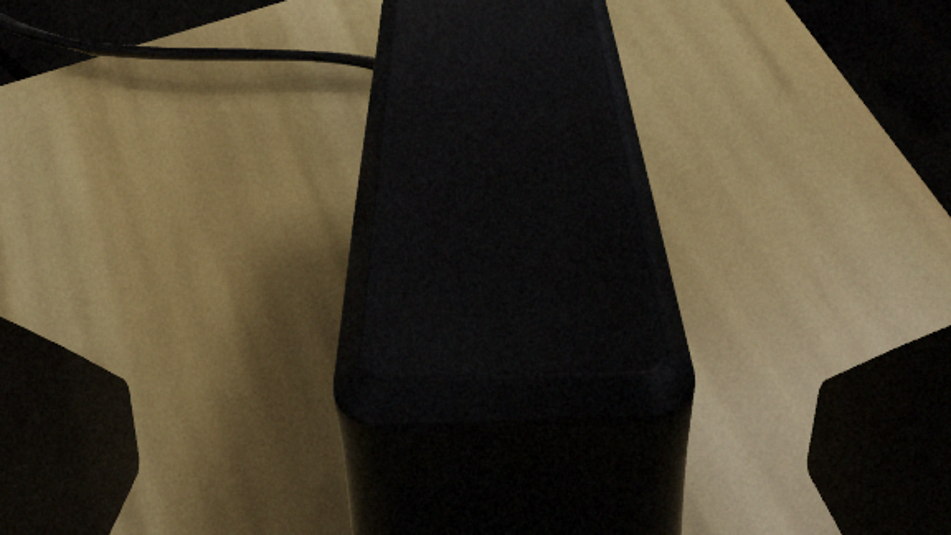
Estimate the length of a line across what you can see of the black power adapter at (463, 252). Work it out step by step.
True size ≈ 2.9 cm
Edges: (348, 252), (665, 252)
Size in pixels = 665 − 348 = 317 px
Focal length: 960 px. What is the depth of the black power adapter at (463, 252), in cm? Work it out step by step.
Distance = focal length × true size / size in pixels = 960 × 2.9 / 317 = 8.8 cm
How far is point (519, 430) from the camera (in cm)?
7.7
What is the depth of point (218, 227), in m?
0.176
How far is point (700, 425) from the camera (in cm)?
15.6
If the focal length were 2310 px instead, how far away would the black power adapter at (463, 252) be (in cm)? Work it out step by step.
Distance = focal length × true size / size in pixels = 2310 × 2.9 / 317 = 21.1 cm
